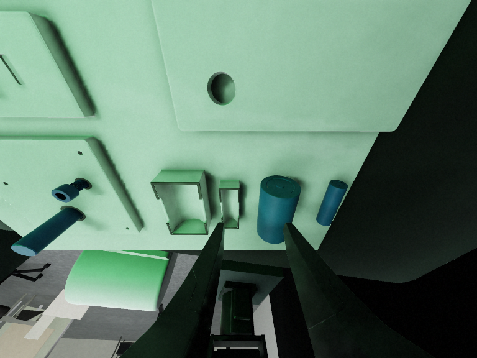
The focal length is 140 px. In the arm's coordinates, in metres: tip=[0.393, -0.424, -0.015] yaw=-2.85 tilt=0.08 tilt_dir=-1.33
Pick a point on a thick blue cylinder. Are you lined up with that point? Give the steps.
Thick blue cylinder: pixel (278, 200)
Going straight down, the gripper lands at: (249, 189)
Offset right in the image ~ 0.019 m
Offset up in the image ~ 0.014 m, after correcting for the viewing angle (in raw pixels, the point is below the landing spot)
Image right, in the arm's axes = (cos(yaw), sin(yaw)) = (cos(-2.85), sin(-2.85)) = (-0.958, -0.287)
Image up, in the arm's axes = (-sin(yaw), cos(yaw)) = (0.287, -0.958)
Move = offset right * image right + offset up * image up = 0.019 * (-0.958, -0.287) + 0.014 * (0.287, -0.958) = (-0.014, -0.019) m
Goal = tip + move = (0.393, -0.424) + (-0.014, -0.019) = (0.379, -0.443) m
Distance to move = sqrt((-0.014)**2 + (-0.019)**2) = 0.024 m
Lined up (within 0.02 m)? 0.024 >= 0.02, so no
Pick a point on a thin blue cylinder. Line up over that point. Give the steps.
Thin blue cylinder: pixel (330, 209)
Going straight down, the gripper lands at: (249, 189)
Offset right in the image ~ 0.077 m
Offset up in the image ~ -0.015 m
Image right, in the arm's axes = (cos(yaw), sin(yaw)) = (cos(-2.85), sin(-2.85)) = (-0.958, -0.287)
Image up, in the arm's axes = (-sin(yaw), cos(yaw)) = (0.287, -0.958)
Move = offset right * image right + offset up * image up = 0.077 * (-0.958, -0.287) + (-0.015) * (0.287, -0.958) = (-0.078, -0.008) m
Goal = tip + move = (0.393, -0.424) + (-0.078, -0.008) = (0.315, -0.432) m
Distance to move = sqrt((-0.078)**2 + (-0.008)**2) = 0.078 m
Lined up already (within 0.02 m)? 0.078 >= 0.02, so no
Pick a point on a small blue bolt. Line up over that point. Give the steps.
Small blue bolt: pixel (66, 196)
Going straight down, the gripper lands at: (249, 189)
Offset right in the image ~ -0.145 m
Offset up in the image ~ 0.015 m, after correcting for the viewing angle (in raw pixels, the point is below the landing spot)
Image right, in the arm's axes = (cos(yaw), sin(yaw)) = (cos(-2.85), sin(-2.85)) = (-0.958, -0.287)
Image up, in the arm's axes = (-sin(yaw), cos(yaw)) = (0.287, -0.958)
Move = offset right * image right + offset up * image up = -0.145 * (-0.958, -0.287) + 0.015 * (0.287, -0.958) = (0.143, 0.027) m
Goal = tip + move = (0.393, -0.424) + (0.143, 0.027) = (0.536, -0.397) m
Distance to move = sqrt(0.143**2 + 0.027**2) = 0.146 m
Lined up already (within 0.02 m)? 0.146 >= 0.02, so no
